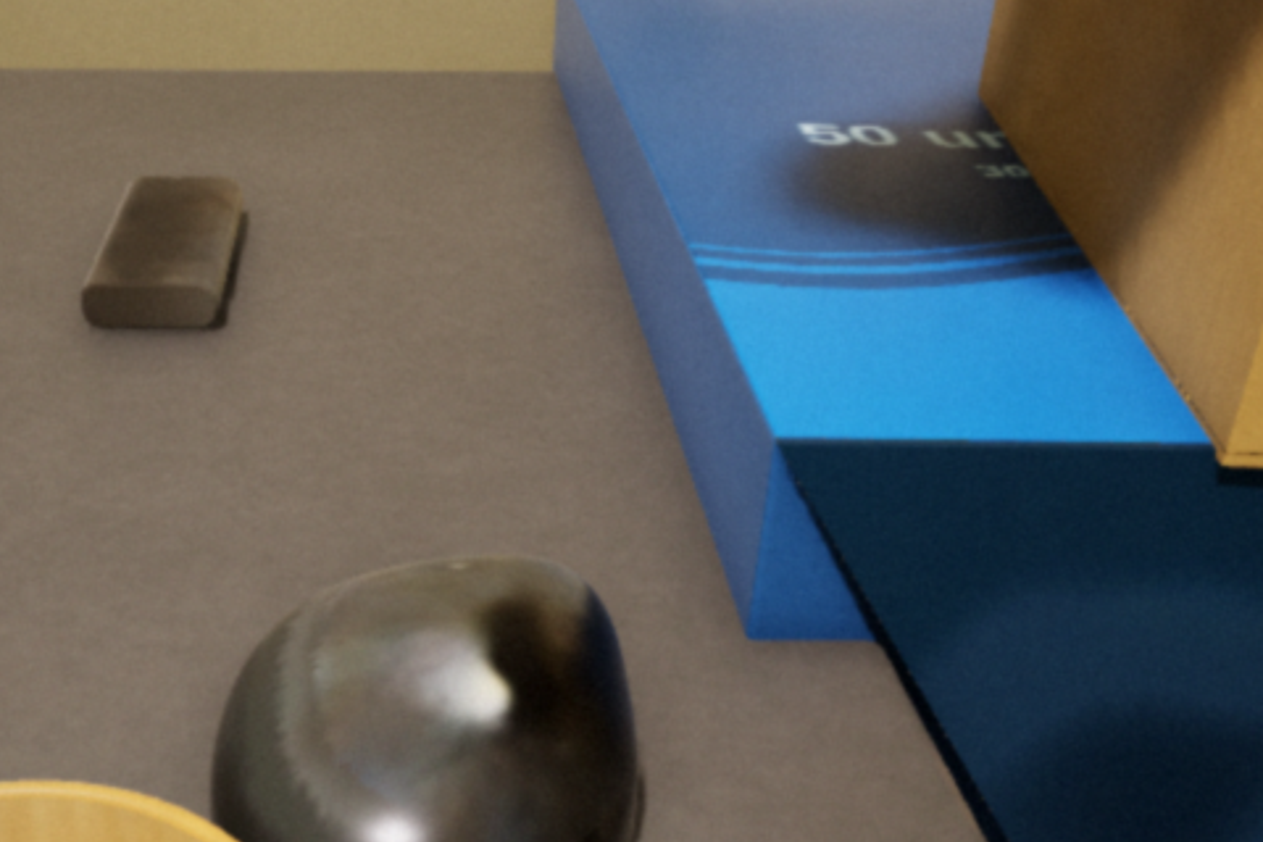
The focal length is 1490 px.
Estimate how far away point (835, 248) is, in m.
0.41
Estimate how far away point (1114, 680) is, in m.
0.33
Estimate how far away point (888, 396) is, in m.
0.33
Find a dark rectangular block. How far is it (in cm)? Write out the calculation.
Position in the image: (196, 219)
Edge pixels: (97, 252), (231, 252)
Size in the image = 231 - 97 = 134 px
Actual size ~ 4.3 cm
Distance from the camera = focal length * actual size / size in the image = 1490 * 4.3 / 134 = 47.8 cm
